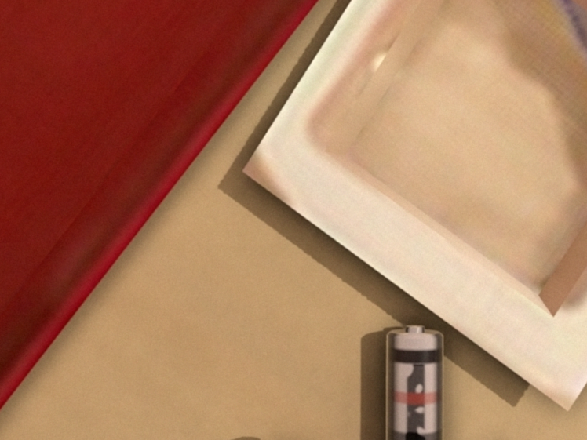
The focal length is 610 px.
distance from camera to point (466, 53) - 0.115 metres
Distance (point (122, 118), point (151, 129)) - 0.008 metres
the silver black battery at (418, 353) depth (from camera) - 0.105 metres
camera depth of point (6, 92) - 0.086 metres
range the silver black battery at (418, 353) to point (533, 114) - 0.050 metres
